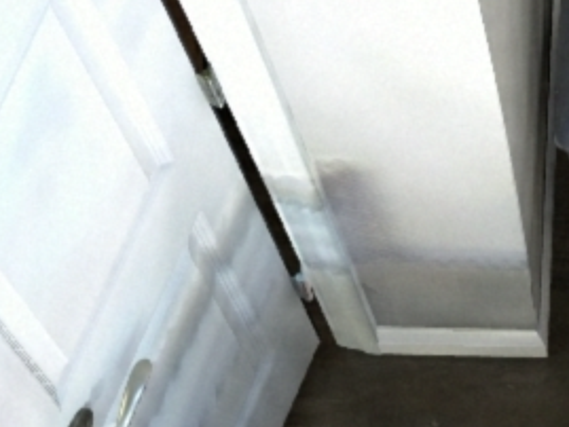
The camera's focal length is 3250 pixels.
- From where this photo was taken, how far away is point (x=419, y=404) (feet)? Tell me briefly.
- That's 14.5 feet.
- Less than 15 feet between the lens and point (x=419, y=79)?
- yes
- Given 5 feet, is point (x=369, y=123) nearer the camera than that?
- no
